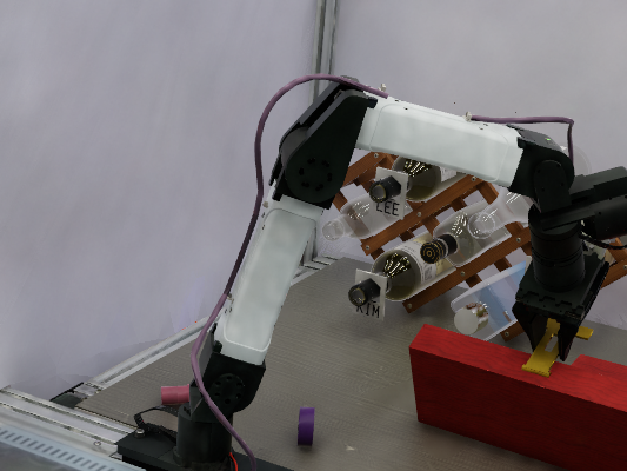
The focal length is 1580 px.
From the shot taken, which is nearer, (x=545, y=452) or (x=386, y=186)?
(x=545, y=452)

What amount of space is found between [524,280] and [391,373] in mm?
359

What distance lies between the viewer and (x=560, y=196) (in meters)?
1.70

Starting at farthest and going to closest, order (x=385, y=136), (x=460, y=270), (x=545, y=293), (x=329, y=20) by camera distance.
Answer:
1. (x=329, y=20)
2. (x=460, y=270)
3. (x=545, y=293)
4. (x=385, y=136)

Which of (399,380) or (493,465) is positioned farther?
(399,380)

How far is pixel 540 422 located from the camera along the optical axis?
6.104 feet

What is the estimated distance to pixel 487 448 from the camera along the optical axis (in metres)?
1.93

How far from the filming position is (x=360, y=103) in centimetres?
164.1

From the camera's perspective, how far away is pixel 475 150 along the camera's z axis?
1.69 m

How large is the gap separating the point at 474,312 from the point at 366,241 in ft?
0.94

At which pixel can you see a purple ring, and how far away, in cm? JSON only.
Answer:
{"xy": [304, 439], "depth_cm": 188.0}

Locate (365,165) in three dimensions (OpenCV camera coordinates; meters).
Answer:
(0.075, -0.102, 2.307)

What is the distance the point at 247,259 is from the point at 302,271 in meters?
0.79

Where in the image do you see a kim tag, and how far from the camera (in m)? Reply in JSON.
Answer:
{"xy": [360, 276], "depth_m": 2.201}

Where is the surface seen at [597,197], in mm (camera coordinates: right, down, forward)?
(309, -42, 1729)

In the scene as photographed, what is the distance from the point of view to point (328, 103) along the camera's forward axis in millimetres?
1720

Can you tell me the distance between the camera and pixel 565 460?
1.88 m

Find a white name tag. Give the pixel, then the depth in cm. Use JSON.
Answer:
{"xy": [399, 206], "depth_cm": 217.9}

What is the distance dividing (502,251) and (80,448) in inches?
27.36

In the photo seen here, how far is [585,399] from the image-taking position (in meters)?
1.80
